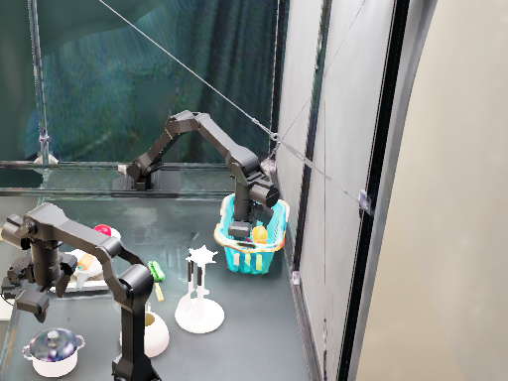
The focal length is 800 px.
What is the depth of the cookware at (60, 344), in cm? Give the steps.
True span ≈ 11.3 cm
Opposite edges: (29, 344), (78, 344)
Span in the image = 78 - 29 = 49 px
Depth = focal length × true span / span in the image = 800 × 11.3 / 49 = 184.5 cm
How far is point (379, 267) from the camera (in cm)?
357.4
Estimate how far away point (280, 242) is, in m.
2.191
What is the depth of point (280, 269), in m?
2.296
